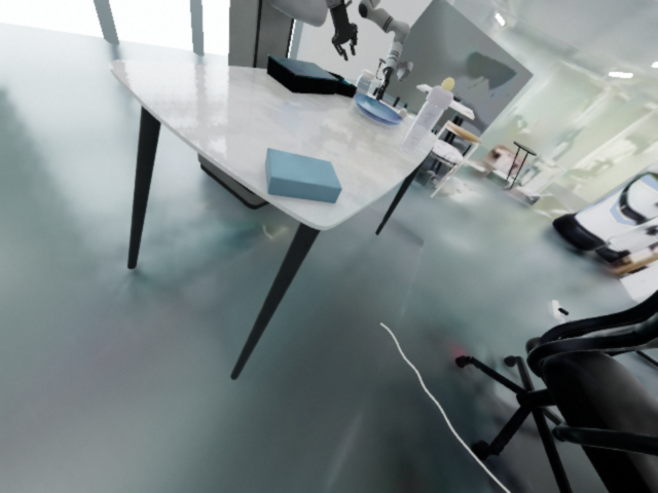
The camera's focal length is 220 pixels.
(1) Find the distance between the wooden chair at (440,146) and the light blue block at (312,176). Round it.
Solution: approx. 96 in
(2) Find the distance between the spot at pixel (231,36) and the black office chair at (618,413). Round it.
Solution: approx. 81 in
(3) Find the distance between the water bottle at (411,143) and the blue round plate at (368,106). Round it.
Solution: approx. 16 in
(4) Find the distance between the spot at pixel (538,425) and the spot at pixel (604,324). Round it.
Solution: approx. 21 in
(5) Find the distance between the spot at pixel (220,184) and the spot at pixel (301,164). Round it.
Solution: approx. 47 in
